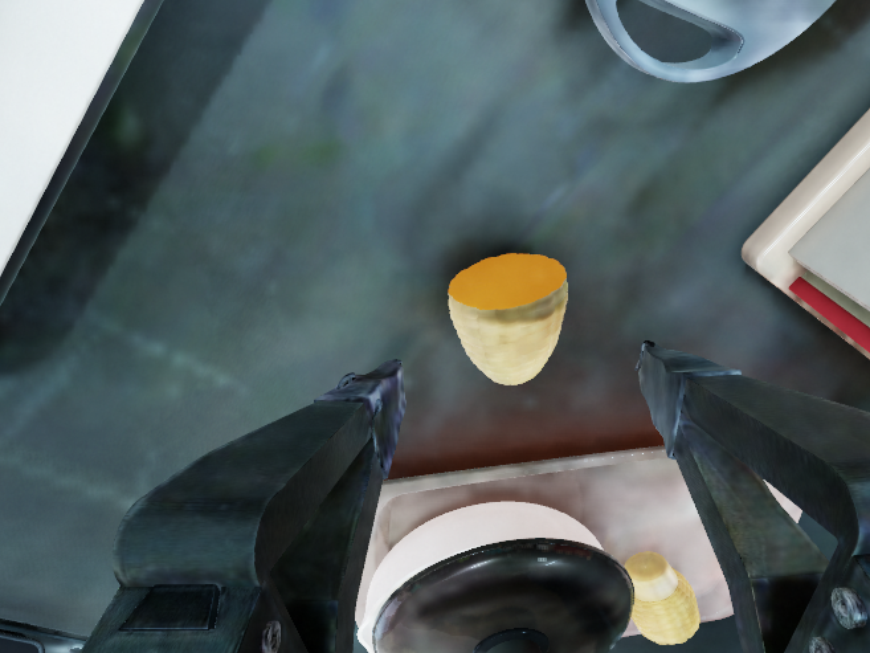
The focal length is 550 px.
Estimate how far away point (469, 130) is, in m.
0.16
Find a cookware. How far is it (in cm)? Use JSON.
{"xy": [535, 611], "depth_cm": 22.1}
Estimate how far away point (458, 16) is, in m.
0.14
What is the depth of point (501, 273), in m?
0.17
